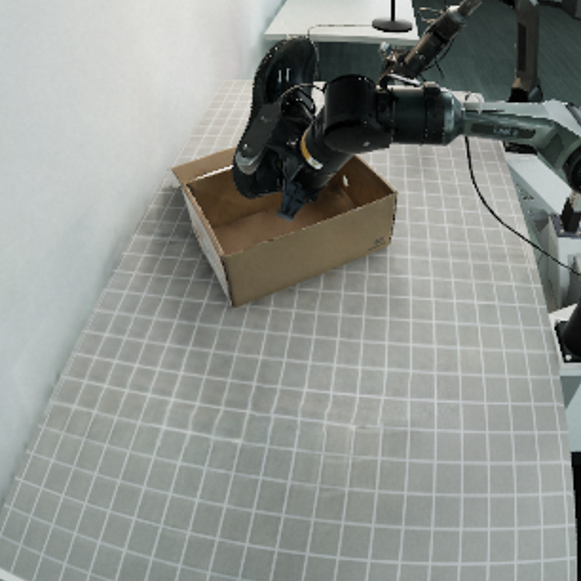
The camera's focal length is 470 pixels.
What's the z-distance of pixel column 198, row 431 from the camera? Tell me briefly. The camera is 25.5 in from pixel column 198, row 431.
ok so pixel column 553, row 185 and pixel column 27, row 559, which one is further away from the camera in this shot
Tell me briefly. It would be pixel column 553, row 185.
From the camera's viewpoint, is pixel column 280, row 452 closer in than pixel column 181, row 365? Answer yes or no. yes
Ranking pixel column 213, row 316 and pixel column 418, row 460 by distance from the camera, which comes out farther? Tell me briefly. I'd go with pixel column 213, row 316.
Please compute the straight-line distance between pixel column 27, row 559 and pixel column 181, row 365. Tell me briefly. Roughly 15.2 in in a straight line.
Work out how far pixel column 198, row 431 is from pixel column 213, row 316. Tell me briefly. It's about 8.2 in.
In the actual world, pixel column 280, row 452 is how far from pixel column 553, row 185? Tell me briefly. About 35.6 in.
